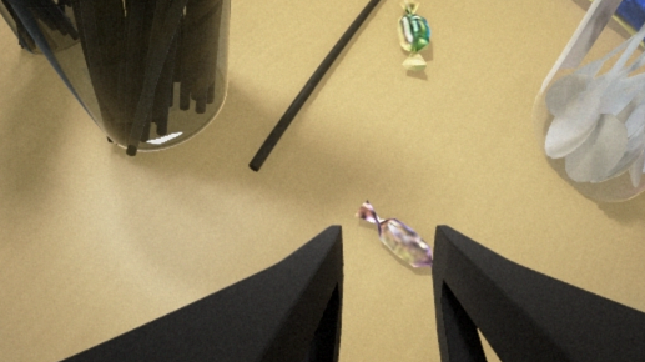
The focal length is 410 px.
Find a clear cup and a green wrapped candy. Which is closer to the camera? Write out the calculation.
Clear cup: pixel (110, 33), depth: about 11.1 cm
Green wrapped candy: pixel (408, 29), depth: about 24.9 cm
Compare the depths: 11.1 < 24.9
Closer: clear cup
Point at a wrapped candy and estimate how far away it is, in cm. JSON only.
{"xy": [409, 240], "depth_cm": 17.6}
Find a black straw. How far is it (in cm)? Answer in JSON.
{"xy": [310, 89], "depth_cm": 21.7}
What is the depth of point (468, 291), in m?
0.065
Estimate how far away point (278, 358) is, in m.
0.039
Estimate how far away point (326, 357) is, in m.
0.078
